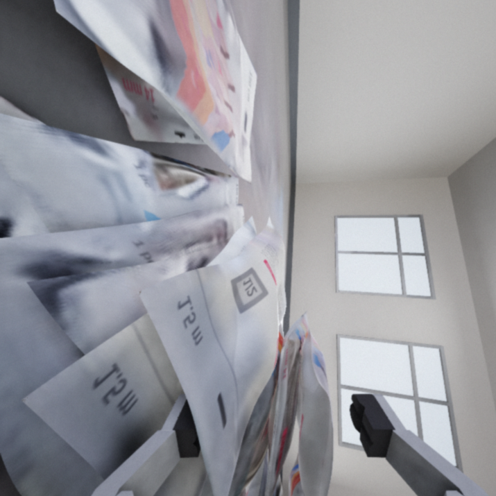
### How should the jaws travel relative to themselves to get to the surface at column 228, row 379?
0.030 m to the left, 0.007 m up and 0.006 m forward, gripper frame.

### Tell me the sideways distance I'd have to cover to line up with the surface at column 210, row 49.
0.057 m to the left to line up with the surface at column 210, row 49.

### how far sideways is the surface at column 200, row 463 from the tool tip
Just about 0.059 m to the left.

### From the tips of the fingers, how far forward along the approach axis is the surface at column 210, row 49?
Around 0.113 m to go.

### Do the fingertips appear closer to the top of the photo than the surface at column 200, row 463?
Yes.

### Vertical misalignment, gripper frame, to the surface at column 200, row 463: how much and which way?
0.086 m down relative to the gripper axis.

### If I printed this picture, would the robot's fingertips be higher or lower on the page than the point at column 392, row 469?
In the picture, the robot's fingertips appear higher than the point at column 392, row 469.

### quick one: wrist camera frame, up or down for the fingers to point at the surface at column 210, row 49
Nudge it up.

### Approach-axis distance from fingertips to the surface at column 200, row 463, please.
0.016 m ahead.

